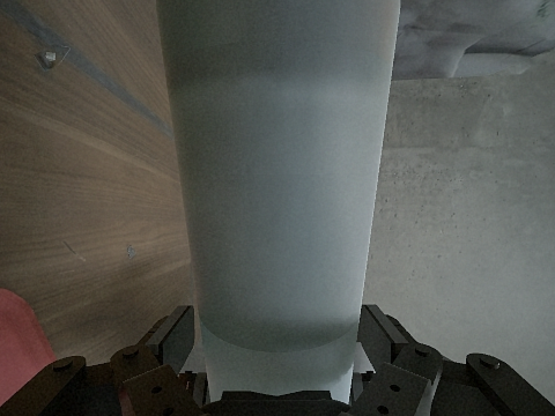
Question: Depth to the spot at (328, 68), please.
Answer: 7.4 cm

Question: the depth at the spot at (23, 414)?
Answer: 6.9 cm

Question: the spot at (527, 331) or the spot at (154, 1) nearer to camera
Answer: the spot at (154, 1)

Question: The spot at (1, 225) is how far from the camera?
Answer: 20.6 cm

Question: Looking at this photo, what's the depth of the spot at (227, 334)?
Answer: 10.0 cm

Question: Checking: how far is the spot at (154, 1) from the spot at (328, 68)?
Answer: 54.0 cm

